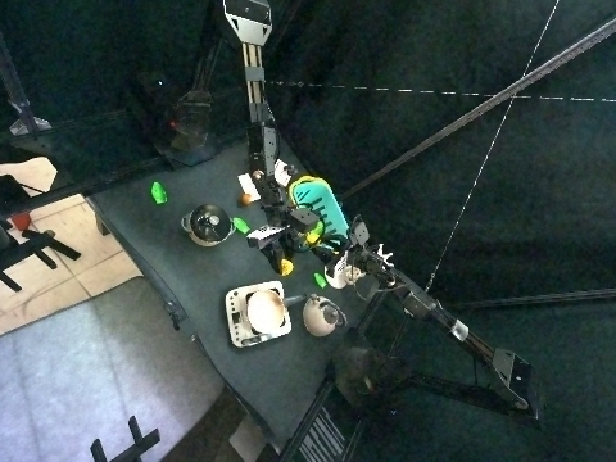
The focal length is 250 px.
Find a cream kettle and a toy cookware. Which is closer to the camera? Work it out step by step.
Cream kettle: pixel (313, 324), depth ~ 77.5 cm
Toy cookware: pixel (211, 230), depth ~ 67.1 cm
Comparison: 67.1 < 77.5
Closer: toy cookware
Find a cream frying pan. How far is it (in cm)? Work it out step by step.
Location: (268, 316)
Edge pixels: (257, 291), (283, 315)
Size in pixels = sqrt((283 - 257)**2 + (315 - 291)**2) = 35 px
True size ~ 10.5 cm
Depth = focal length * true size / size in pixels = 250 * 10.5 / 35 = 75.0 cm
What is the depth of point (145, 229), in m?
0.652
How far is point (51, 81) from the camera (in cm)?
53.4
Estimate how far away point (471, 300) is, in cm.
91.4
